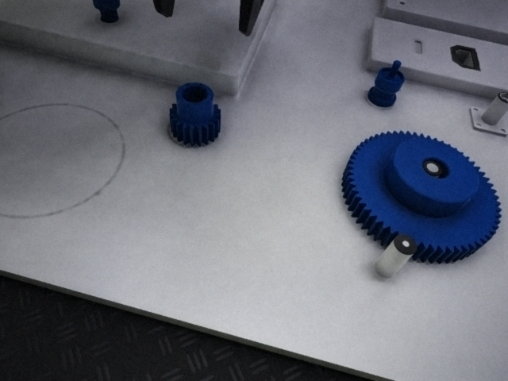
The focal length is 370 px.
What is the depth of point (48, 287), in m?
0.127
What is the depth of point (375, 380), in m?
0.120
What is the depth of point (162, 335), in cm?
12.3
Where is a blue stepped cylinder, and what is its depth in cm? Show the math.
Position in the image: (383, 78)
Endpoints: (377, 106), (399, 61)
Apparent size = √((399 − 377)² + (106 − 61)²) = 50 px
Physical size ≈ 2.4 cm
Distance = focal length × physical size / apparent size = 370 × 2.4 / 50 = 17.8 cm
